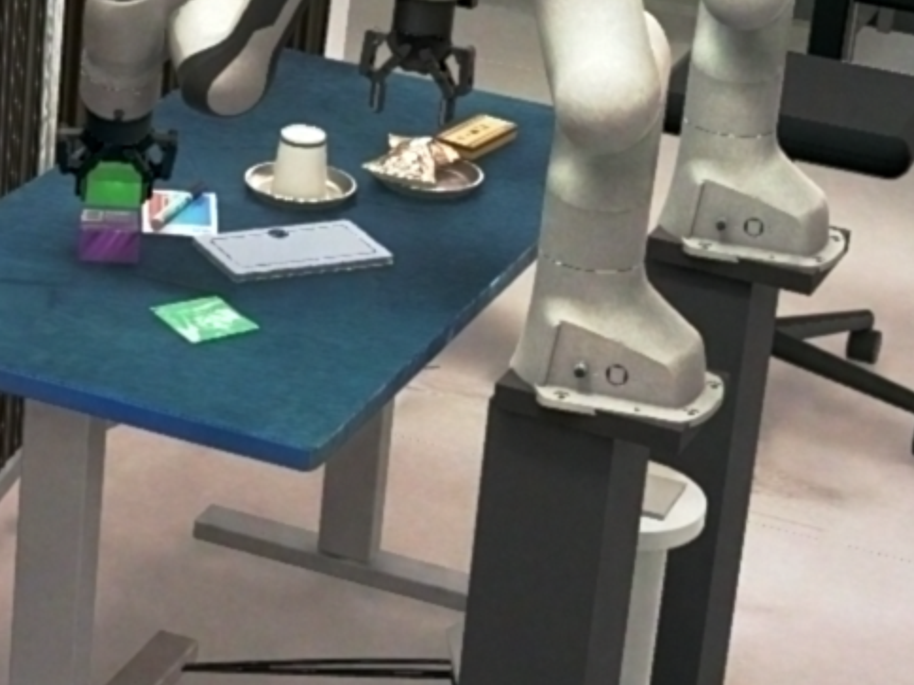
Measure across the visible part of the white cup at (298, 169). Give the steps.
Physical size ≈ 9.6 cm
Edge pixels: (298, 125), (298, 200)
Size in pixels = 200 − 125 = 75 px
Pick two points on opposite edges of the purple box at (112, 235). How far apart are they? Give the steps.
Physical size ≈ 6.8 cm
Edge pixels: (79, 235), (139, 235)
Size in pixels = 139 − 79 = 60 px
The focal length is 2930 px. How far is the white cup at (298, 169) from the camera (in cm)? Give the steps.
Depth = focal length × physical size ÷ size in pixels = 2930 × 9.6 ÷ 75 = 375.0 cm
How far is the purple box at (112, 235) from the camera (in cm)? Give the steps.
Depth = focal length × physical size ÷ size in pixels = 2930 × 6.8 ÷ 60 = 332.1 cm
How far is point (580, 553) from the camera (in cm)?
307.0
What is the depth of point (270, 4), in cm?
303.0
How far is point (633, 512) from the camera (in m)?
3.152
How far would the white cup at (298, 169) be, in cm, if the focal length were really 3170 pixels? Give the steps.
Depth = focal length × physical size ÷ size in pixels = 3170 × 9.6 ÷ 75 = 405.8 cm
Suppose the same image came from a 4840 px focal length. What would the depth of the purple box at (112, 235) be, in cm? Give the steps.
Depth = focal length × physical size ÷ size in pixels = 4840 × 6.8 ÷ 60 = 548.5 cm
